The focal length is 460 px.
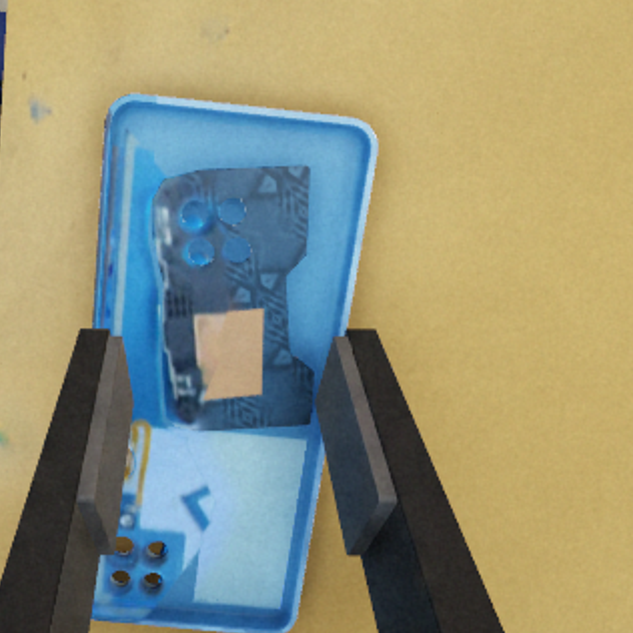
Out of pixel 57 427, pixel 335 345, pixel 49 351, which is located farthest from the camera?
pixel 49 351

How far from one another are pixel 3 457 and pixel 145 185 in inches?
3.91

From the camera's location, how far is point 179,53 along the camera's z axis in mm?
114

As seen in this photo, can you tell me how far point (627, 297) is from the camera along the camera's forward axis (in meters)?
0.17

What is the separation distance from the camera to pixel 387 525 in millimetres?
90

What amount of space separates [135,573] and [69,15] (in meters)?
0.17

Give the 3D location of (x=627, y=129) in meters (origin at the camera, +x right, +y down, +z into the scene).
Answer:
(0.081, -0.055, 0.152)

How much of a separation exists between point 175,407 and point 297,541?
6.2 cm

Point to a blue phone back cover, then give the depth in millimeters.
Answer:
(255, 525), 156 millimeters

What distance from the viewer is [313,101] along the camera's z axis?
12.7 cm

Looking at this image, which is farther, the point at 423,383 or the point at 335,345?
the point at 423,383

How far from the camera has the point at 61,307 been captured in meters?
0.12

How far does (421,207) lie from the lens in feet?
0.47

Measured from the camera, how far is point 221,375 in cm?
13.4

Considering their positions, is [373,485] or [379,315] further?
[379,315]

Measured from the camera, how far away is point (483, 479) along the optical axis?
0.18 m

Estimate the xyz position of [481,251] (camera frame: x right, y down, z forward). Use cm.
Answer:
(4.4, -2.1, 15.2)

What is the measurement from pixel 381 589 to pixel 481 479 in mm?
90
